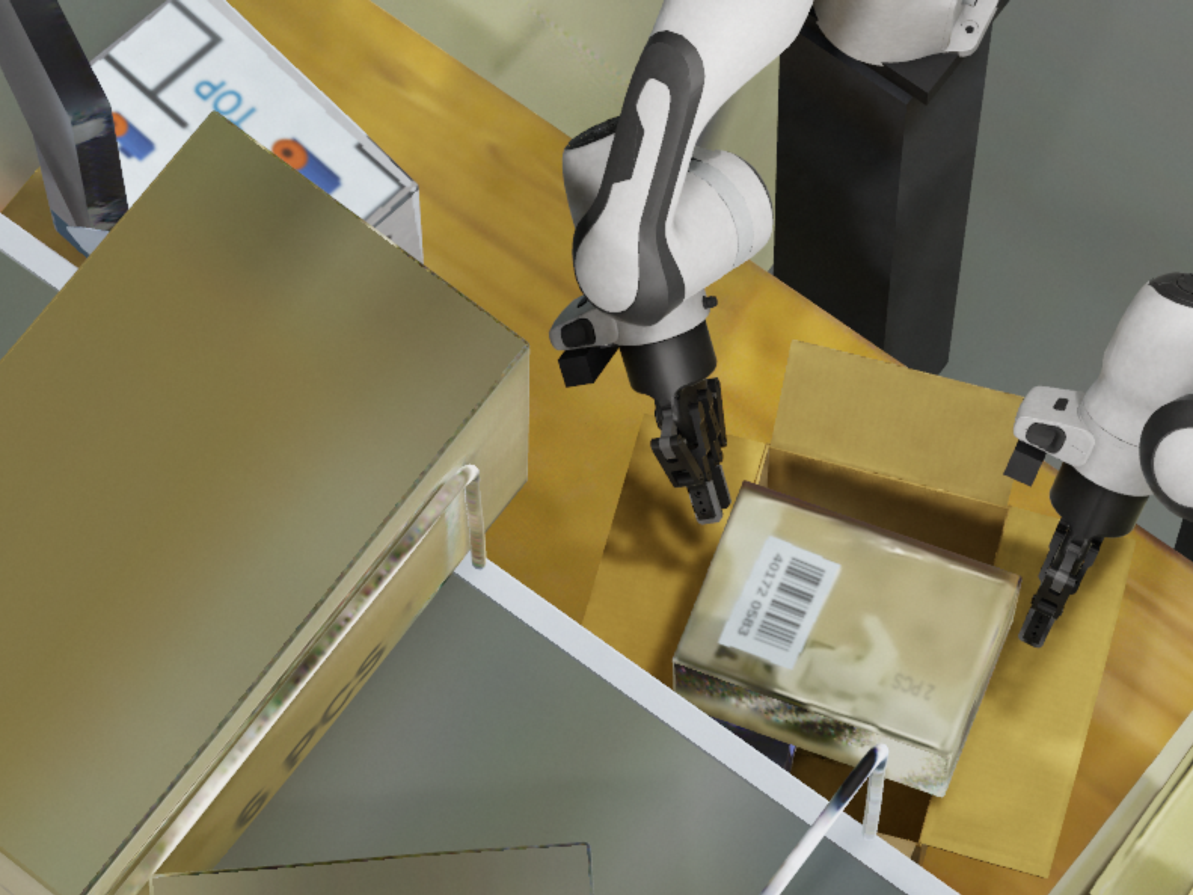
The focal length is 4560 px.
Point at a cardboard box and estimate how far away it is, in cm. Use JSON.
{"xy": [857, 627], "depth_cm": 373.0}
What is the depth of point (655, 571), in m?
3.877
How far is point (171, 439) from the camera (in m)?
3.169
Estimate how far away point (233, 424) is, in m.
3.172
